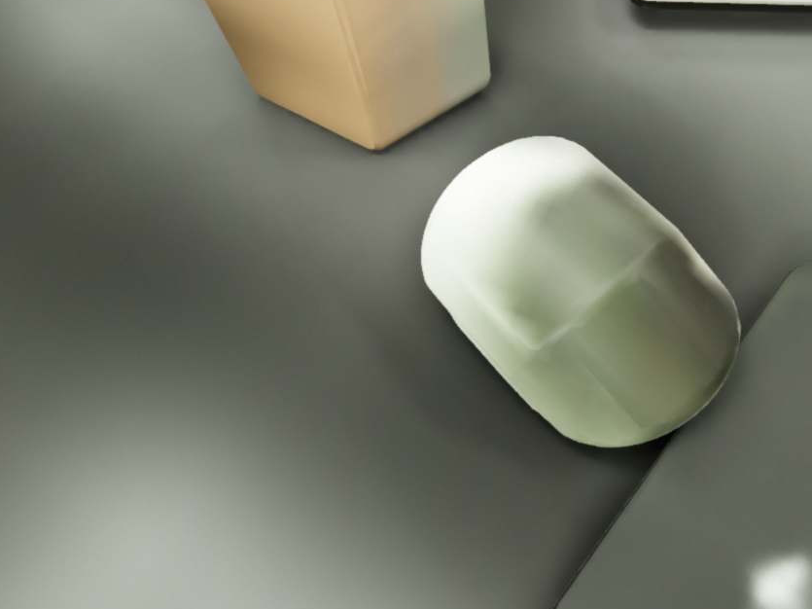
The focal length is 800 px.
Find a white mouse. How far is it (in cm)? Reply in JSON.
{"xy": [491, 252], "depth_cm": 19.4}
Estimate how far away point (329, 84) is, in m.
0.24
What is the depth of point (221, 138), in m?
0.26
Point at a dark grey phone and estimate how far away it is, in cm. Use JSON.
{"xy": [740, 490], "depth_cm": 19.5}
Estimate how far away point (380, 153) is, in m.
0.26
